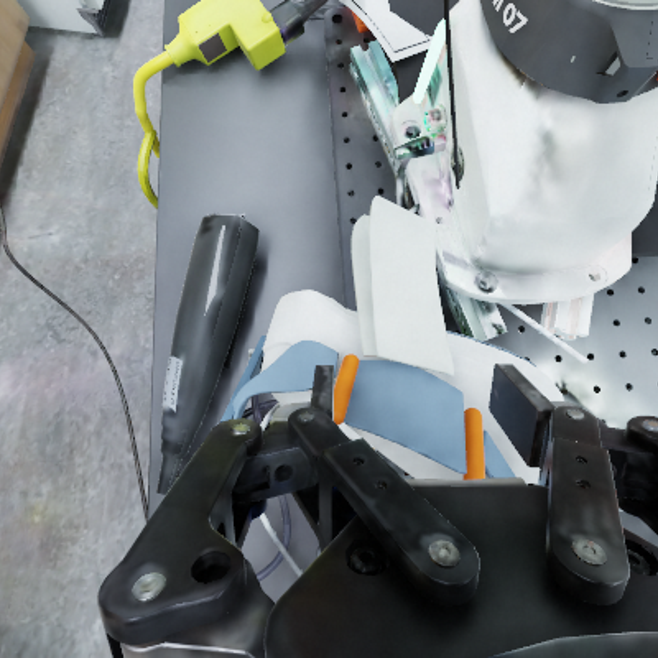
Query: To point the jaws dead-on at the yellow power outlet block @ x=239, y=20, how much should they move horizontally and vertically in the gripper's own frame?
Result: left 11.2 centimetres, then up 21.3 centimetres
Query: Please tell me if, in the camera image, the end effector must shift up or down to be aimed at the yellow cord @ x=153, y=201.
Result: up
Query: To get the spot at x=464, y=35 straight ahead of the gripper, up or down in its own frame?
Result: up
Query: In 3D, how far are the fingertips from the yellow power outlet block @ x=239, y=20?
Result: 36.1 centimetres
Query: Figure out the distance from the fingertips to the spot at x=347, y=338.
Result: 6.6 centimetres
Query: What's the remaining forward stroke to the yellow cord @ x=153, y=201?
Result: 32.5 centimetres
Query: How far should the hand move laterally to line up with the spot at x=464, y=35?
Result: right 4.6 centimetres
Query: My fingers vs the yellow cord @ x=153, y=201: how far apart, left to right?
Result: left 23.1 centimetres
